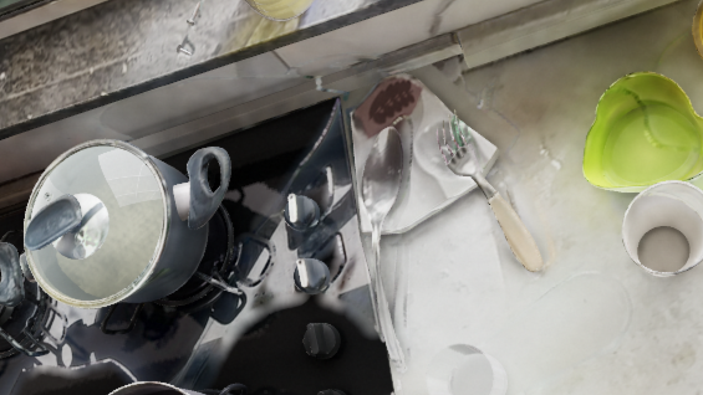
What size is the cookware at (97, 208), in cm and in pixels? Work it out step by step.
Actual size ≈ 17.0 cm
Opposite edges: (97, 139), (97, 307)
Apparent size = 307 - 139 = 168 px
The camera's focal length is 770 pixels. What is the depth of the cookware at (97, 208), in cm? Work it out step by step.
Distance from the camera = focal length · actual size / apparent size = 770 · 17.0 / 168 = 77.9 cm
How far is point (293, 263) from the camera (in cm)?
85.6
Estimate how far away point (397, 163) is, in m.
0.826
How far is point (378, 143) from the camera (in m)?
0.834
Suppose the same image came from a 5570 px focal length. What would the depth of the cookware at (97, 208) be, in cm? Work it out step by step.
Distance from the camera = focal length · actual size / apparent size = 5570 · 17.0 / 168 = 563.6 cm
